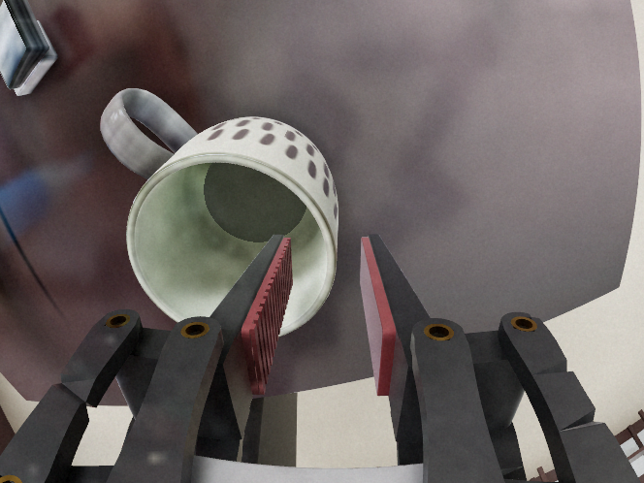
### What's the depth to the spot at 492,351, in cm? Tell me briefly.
The depth of the spot at 492,351 is 6.0 centimeters.

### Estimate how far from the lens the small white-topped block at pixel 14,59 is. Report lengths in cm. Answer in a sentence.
The small white-topped block at pixel 14,59 sits 12.8 centimeters from the camera.

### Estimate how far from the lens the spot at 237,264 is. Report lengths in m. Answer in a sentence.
The spot at 237,264 has a depth from the camera of 0.222 meters.

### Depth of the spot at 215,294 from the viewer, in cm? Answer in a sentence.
From where the picture was taken, the spot at 215,294 is about 18.7 centimeters away.

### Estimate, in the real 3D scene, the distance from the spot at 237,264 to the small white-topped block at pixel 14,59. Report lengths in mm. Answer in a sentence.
The segment joining the spot at 237,264 and the small white-topped block at pixel 14,59 has a length of 216 millimeters.

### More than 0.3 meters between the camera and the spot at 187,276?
No

